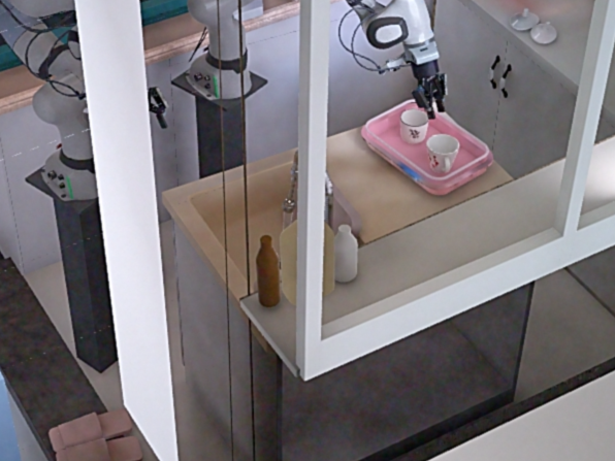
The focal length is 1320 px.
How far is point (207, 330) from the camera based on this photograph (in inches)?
147.69

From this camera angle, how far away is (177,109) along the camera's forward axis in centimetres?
441.6

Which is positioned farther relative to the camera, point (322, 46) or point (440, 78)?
point (440, 78)

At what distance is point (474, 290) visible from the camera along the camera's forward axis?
3.08 m

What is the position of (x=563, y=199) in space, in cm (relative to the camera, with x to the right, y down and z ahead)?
(59.4, -7.2, 309.2)

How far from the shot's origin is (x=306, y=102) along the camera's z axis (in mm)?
2435

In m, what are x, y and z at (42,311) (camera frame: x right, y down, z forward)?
(-0.882, 0.272, 4.358)

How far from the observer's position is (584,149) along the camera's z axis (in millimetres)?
2977

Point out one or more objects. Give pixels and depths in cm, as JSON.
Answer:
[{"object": "brown bottle", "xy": [270, 271], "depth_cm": 299.3}, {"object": "white mug", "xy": [447, 154], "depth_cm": 367.5}, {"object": "pink slippers", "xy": [59, 441], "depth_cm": 393.5}]

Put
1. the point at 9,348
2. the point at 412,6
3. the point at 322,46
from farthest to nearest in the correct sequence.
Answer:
the point at 9,348 → the point at 412,6 → the point at 322,46

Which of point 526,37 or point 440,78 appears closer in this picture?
point 440,78

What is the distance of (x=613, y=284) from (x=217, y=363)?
137.4 cm

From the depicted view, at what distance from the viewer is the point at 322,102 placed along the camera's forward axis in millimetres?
2443

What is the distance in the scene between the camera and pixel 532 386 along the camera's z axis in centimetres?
415.6

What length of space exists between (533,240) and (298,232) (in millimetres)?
714

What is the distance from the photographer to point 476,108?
15.417ft

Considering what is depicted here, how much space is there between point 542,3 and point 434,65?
991 millimetres

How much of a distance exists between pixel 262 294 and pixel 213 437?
1.06 metres
